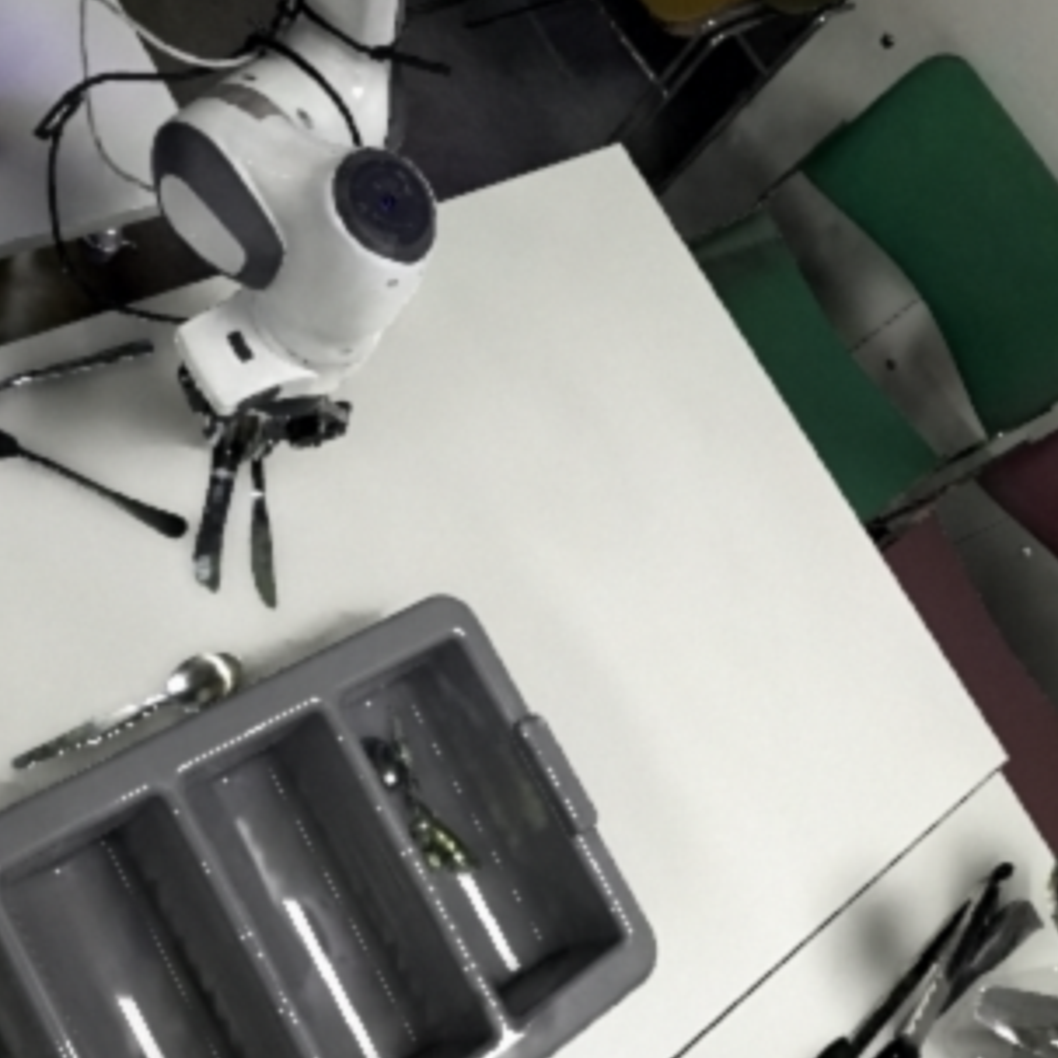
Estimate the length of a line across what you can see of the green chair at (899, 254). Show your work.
Physical size ≈ 48.1 cm
Endpoints: (825, 136), (1011, 432)
Size in pixels = sqrt((1011 - 825)^2 + (432 - 136)^2) = 350 px
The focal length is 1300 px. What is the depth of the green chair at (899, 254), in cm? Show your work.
Distance = focal length * physical size / size in pixels = 1300 * 48.1 / 350 = 178.7 cm
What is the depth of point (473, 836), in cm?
102.5
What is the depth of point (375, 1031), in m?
0.945
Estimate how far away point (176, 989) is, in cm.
89.2
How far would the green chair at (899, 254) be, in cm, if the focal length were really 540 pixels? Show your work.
Distance = focal length * physical size / size in pixels = 540 * 48.1 / 350 = 74.2 cm
